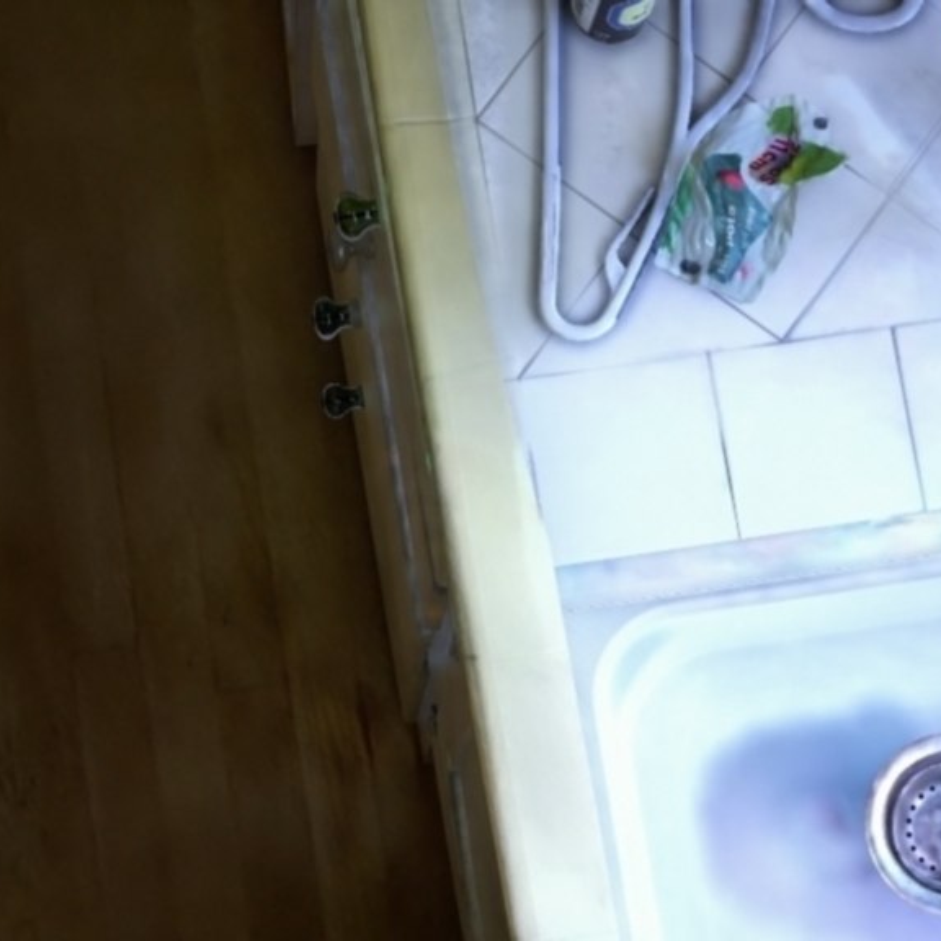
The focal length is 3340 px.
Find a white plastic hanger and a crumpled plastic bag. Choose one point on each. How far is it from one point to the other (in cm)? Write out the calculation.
White plastic hanger: pixel (624, 280), depth: about 188.6 cm
Crumpled plastic bag: pixel (726, 231), depth: about 187.7 cm
Gap in the image plane: about 6.3 cm
Depth gap = 188.6 - 187.7 = 0.9 cm
Straight-line distance = sqrt(gap in the image plane^2 + depth gap^2) = sqrt(6.3^2 + 0.9^2) = 6.4 cm
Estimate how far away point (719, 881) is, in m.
2.01
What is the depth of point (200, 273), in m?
2.80
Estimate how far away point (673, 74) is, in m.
1.92
